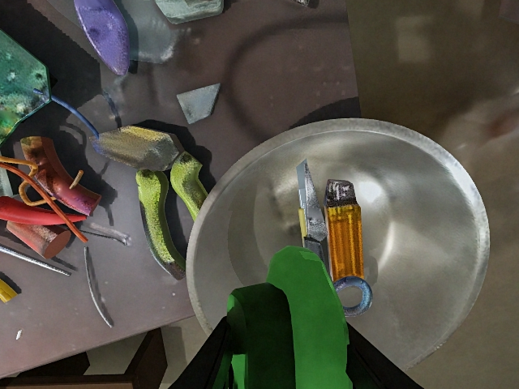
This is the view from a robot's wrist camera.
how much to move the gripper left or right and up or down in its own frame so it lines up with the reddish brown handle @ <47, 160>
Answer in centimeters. The gripper should go 14.9 cm to the left and 5.4 cm up.
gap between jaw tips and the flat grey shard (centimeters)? The gap is 14.4 cm.
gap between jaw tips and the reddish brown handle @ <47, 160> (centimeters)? The gap is 17.9 cm.
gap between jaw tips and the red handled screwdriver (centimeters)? The gap is 22.3 cm.
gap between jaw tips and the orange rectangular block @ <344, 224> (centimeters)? The gap is 10.1 cm.
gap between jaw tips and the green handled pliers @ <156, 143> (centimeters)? The gap is 13.2 cm.
